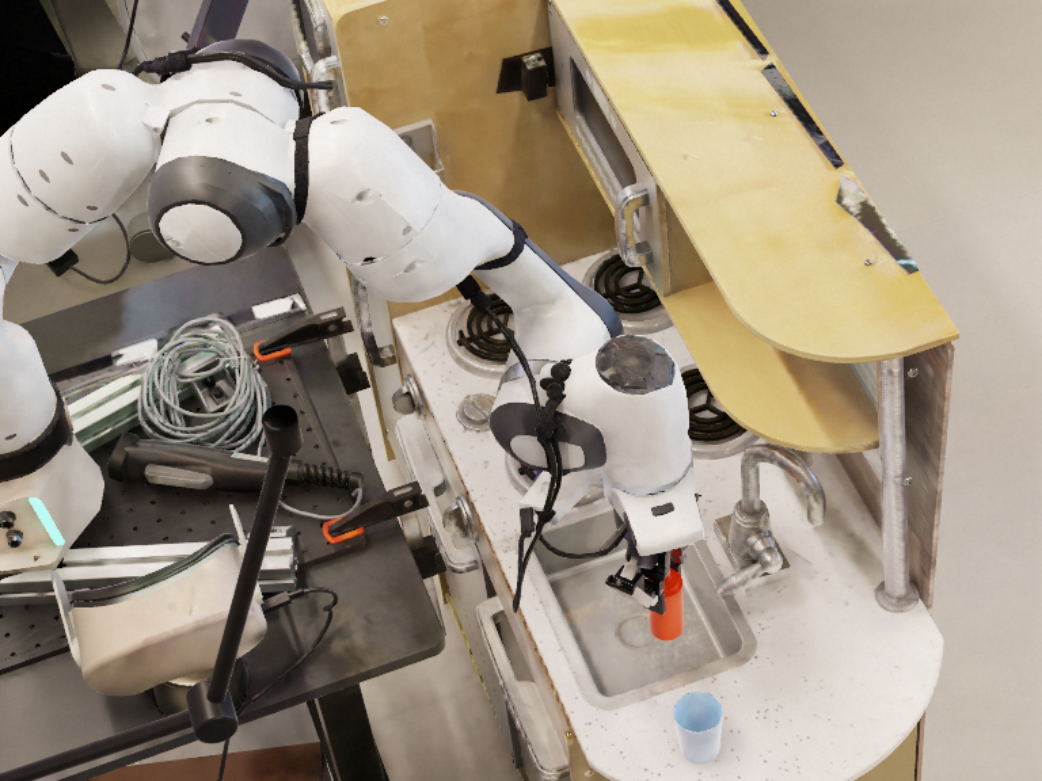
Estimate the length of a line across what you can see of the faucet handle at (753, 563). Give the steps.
True size: about 6.9 cm
Endpoints: (719, 584), (777, 550)
Size in pixels = sqrt((777 - 719)^2 + (584 - 550)^2) = 67 px
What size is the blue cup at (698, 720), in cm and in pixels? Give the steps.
True size: about 7.4 cm
Endpoints: (698, 691), (698, 764)
Size in pixels = 764 - 691 = 73 px
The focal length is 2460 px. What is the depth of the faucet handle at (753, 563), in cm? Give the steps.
Distance = focal length * true size / size in pixels = 2460 * 6.9 / 67 = 253.3 cm
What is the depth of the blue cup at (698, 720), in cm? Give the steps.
Distance = focal length * true size / size in pixels = 2460 * 7.4 / 73 = 249.4 cm
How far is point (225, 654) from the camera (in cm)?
205.1
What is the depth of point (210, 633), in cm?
225.3
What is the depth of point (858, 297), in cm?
224.2
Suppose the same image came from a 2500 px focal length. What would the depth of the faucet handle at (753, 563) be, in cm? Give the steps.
Distance = focal length * true size / size in pixels = 2500 * 6.9 / 67 = 257.5 cm
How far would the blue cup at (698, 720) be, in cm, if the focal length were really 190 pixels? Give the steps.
Distance = focal length * true size / size in pixels = 190 * 7.4 / 73 = 19.3 cm
